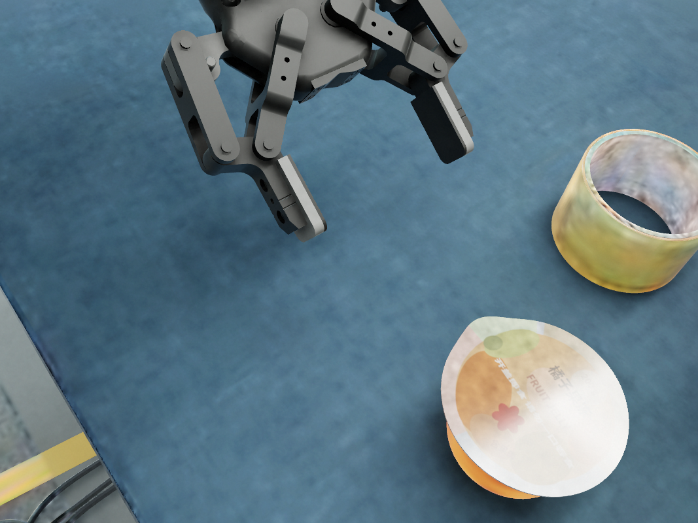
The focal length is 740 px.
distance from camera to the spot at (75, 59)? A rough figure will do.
0.53 m
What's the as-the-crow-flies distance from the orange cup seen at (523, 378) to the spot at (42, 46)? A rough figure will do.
0.41 m
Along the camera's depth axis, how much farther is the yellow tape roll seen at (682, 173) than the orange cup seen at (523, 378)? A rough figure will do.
0.12 m
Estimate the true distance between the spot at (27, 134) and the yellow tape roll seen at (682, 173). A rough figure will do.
0.42 m
